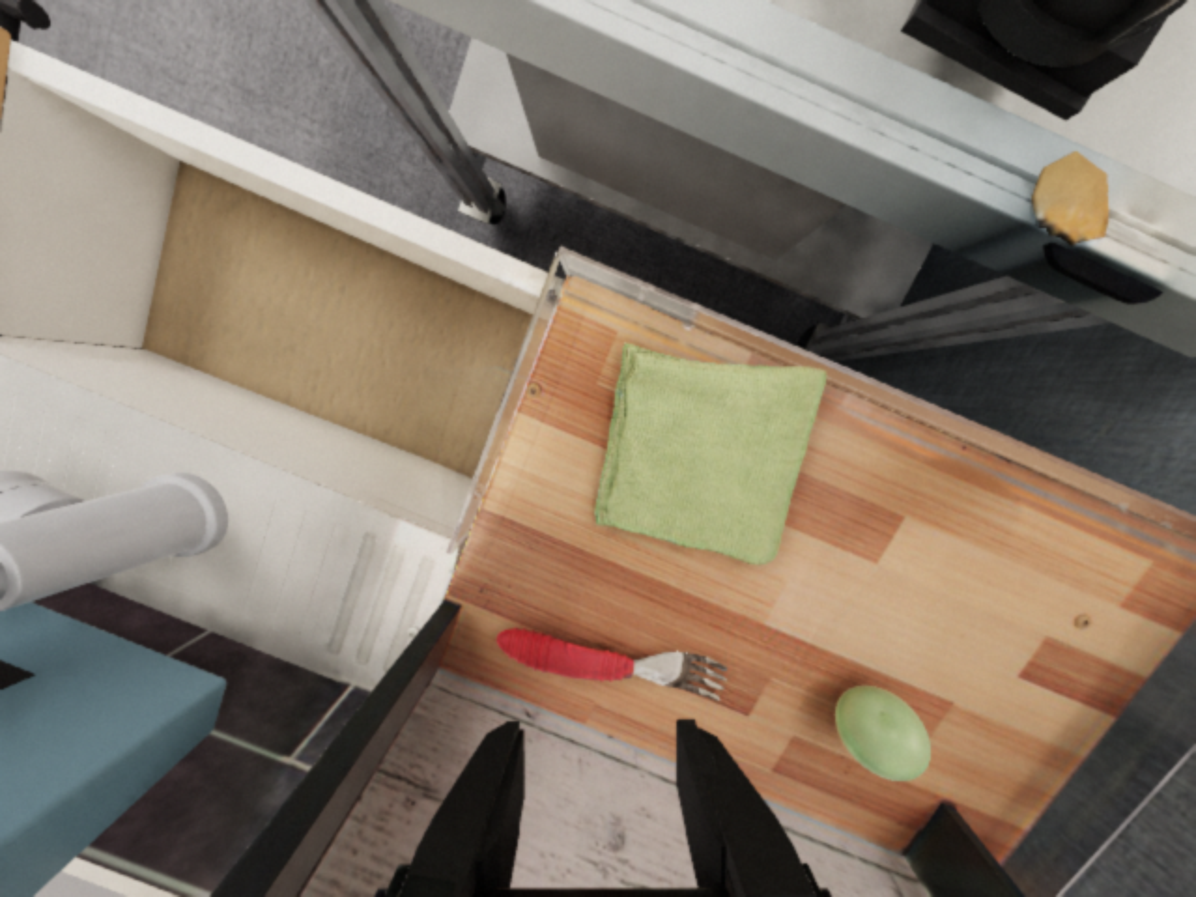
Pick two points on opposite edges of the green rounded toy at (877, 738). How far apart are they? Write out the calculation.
Physical size: about 4.0 cm
Edges: (856, 760), (910, 706)
Size in the image = sqrt((910 - 856)^2 + (760 - 706)^2) = 76 px
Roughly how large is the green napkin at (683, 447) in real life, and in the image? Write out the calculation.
Physical size: about 10.1 cm
Edges: (609, 434), (799, 469)
Size in the image = sqrt((799 - 609)^2 + (469 - 434)^2) = 193 px
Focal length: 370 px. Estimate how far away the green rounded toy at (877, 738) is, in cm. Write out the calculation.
Distance = focal length * physical size / size in the image = 370 * 4.0 / 76 = 19.5 cm
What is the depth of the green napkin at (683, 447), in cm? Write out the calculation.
Distance = focal length * physical size / size in the image = 370 * 10.1 / 193 = 19.4 cm
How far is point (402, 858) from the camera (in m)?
0.143
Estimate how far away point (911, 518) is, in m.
0.202
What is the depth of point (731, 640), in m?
0.217
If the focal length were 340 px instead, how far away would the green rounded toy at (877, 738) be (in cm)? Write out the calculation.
Distance = focal length * physical size / size in the image = 340 * 4.0 / 76 = 17.9 cm
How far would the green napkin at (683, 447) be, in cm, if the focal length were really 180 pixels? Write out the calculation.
Distance = focal length * physical size / size in the image = 180 * 10.1 / 193 = 9.4 cm
